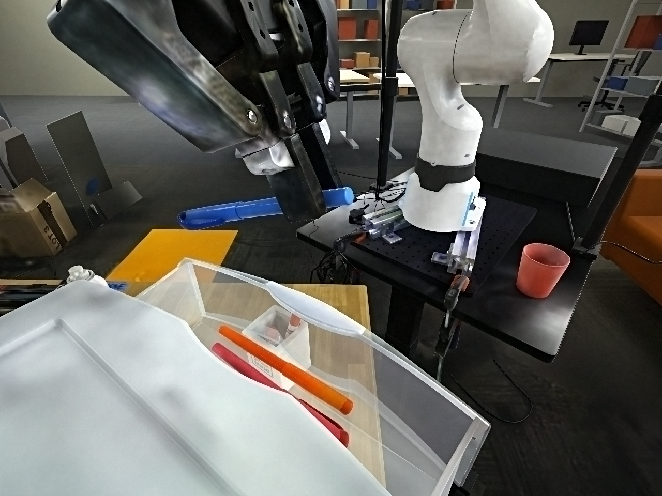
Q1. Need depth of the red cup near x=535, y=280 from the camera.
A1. about 604 millimetres

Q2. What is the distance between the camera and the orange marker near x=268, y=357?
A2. about 263 millimetres

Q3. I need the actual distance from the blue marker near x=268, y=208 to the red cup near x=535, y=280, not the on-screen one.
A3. about 593 millimetres

